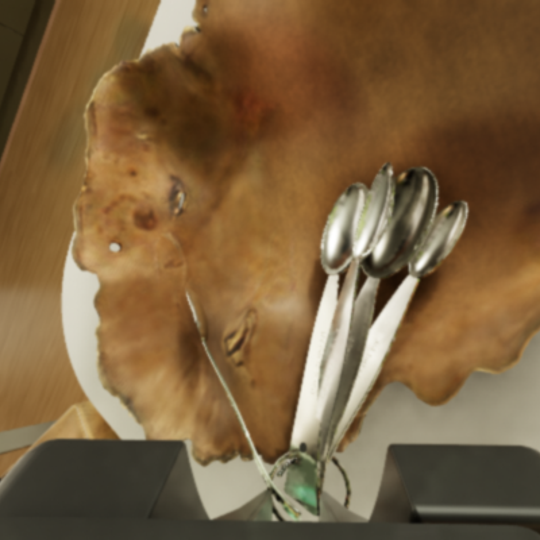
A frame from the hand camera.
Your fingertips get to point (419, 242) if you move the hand 50 millimetres right, 88 millimetres up and 44 millimetres forward.
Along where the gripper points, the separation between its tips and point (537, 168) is 48 millimetres.
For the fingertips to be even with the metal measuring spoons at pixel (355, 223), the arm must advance 75 millimetres.
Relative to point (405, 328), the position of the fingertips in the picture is lower.
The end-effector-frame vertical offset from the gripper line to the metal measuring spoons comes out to 88 millimetres up.
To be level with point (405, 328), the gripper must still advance 34 millimetres.
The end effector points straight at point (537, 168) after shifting 92 millimetres right and 116 millimetres up.
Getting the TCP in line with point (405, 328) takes 45 millimetres right and 54 millimetres up.
